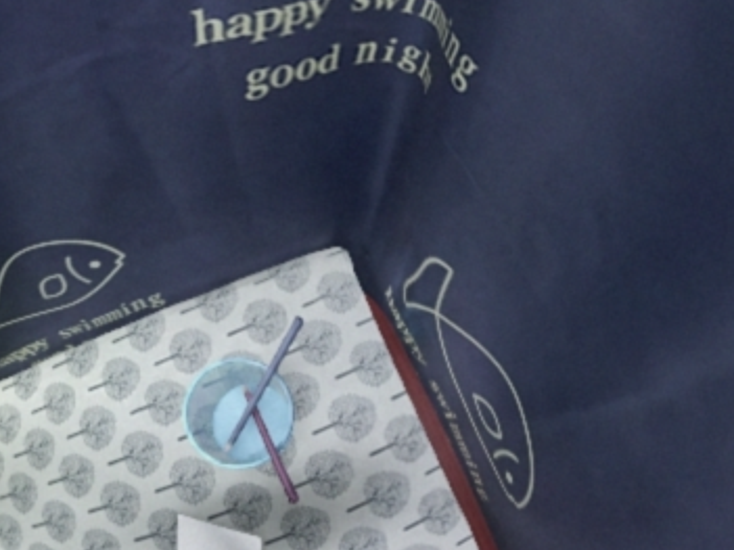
camera-to-blue-grey pencil at (289,341) minus camera-to-dark purple pencil at (285,475)? Use a full sentence. Behind the dark purple pencil at (285,475), at a greater camera distance, sits the blue-grey pencil at (289,341), by 0.042 metres.
What distance separates the surface at (260,341) from the camera? Use a full sentence. The surface at (260,341) lies at roughly 0.405 metres from the camera.
Please verify whether the lens is less than 0.57 metres from the surface at (7,492). (yes/no) Yes.
If I drew a straight line from the dark purple pencil at (285,475) to the blue-grey pencil at (289,341), how long would it be? Use a full sentence. distance from the dark purple pencil at (285,475) to the blue-grey pencil at (289,341) is roughly 0.095 metres
Does the surface at (47,427) or the surface at (59,525) sit farther from the camera? Use a full sentence. Depth comparison of the surface at (47,427) and the surface at (59,525): the farther is the surface at (47,427).
Estimate how far from the lens the surface at (327,444) is. Use a full sentence. The camera sees the surface at (327,444) at a depth of 0.368 metres.
